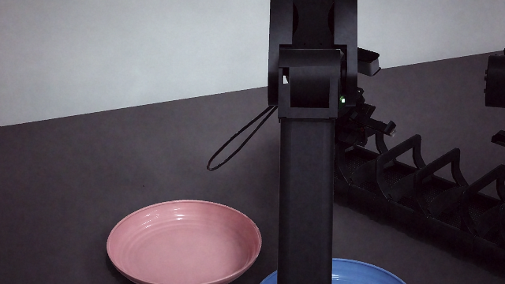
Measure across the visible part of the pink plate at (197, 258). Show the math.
Physical size ≈ 20.0 cm
Opposite edges: (107, 241), (261, 241)
Size in the image = 261 - 107 = 154 px
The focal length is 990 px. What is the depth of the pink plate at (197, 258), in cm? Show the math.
Distance from the camera = focal length × physical size / size in the image = 990 × 20.0 / 154 = 128.6 cm
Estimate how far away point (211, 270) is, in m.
1.258
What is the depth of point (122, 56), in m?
1.650
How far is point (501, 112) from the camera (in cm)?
167.8
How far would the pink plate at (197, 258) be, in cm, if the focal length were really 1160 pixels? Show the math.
Distance from the camera = focal length × physical size / size in the image = 1160 × 20.0 / 154 = 150.6 cm
